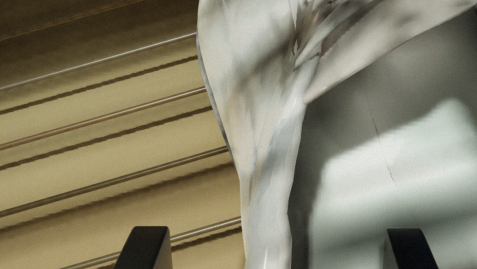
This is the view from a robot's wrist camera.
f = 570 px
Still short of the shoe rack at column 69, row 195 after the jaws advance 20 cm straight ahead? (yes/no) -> no
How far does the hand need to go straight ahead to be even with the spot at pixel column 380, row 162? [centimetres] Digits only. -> 7
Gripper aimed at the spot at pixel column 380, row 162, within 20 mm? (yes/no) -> no
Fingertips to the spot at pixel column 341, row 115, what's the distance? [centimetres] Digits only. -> 9
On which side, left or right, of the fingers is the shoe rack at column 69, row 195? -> left
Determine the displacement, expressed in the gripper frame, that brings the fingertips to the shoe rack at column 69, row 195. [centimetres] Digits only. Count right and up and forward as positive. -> (-8, -3, 10)
